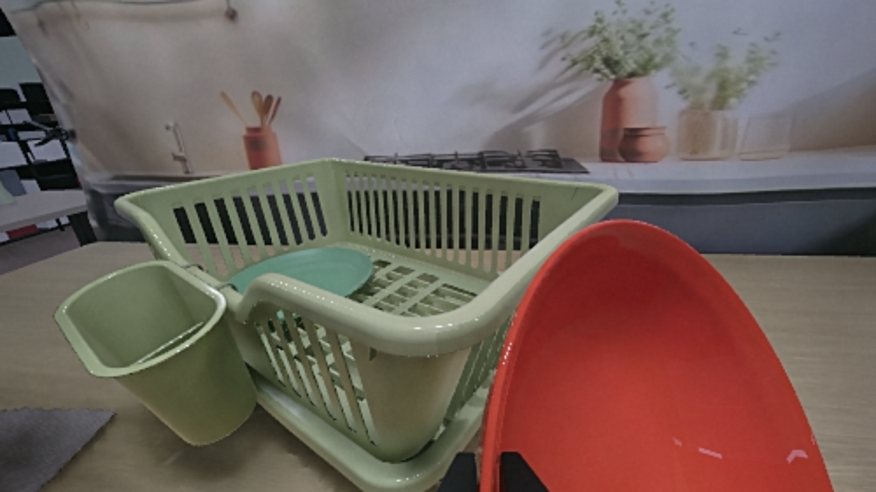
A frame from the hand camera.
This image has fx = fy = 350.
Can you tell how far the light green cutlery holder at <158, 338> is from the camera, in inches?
It's about 12 inches away.
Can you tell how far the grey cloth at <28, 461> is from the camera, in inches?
It's about 12 inches away.
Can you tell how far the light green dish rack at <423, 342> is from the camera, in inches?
It's about 5 inches away.
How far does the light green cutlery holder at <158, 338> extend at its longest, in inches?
About 6 inches.
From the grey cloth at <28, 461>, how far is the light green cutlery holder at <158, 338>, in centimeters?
My estimate is 15 centimeters.
